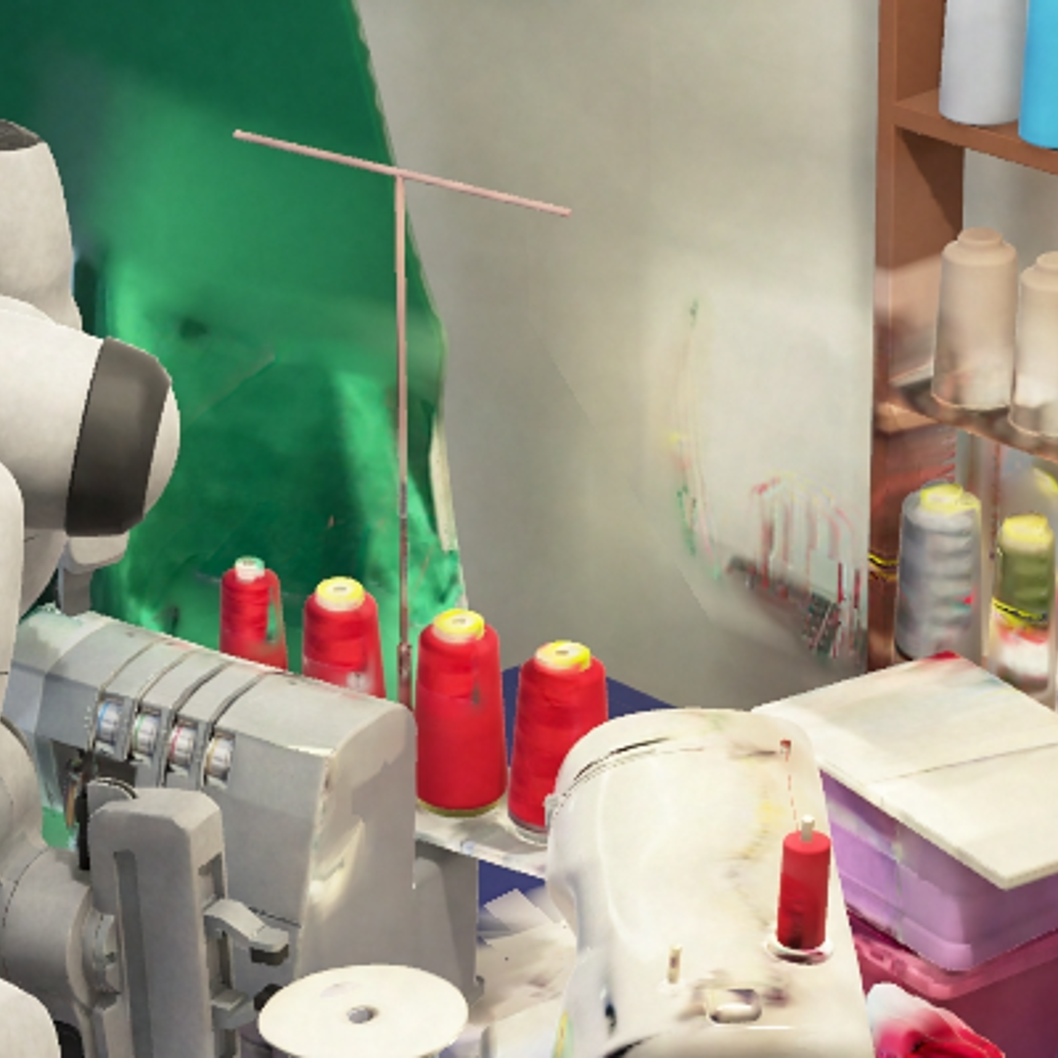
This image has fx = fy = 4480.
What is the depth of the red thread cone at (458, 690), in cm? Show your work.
Real span ~ 13.4 cm
Edges: (456, 608), (463, 817)
Span in the image = sqrt((463 - 456)**2 + (817 - 608)**2) = 209 px
Depth = focal length * real span / span in the image = 4480 * 13.4 / 209 = 287.2 cm
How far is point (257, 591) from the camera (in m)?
2.84
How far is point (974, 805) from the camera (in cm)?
270.0
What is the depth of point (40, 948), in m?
2.60
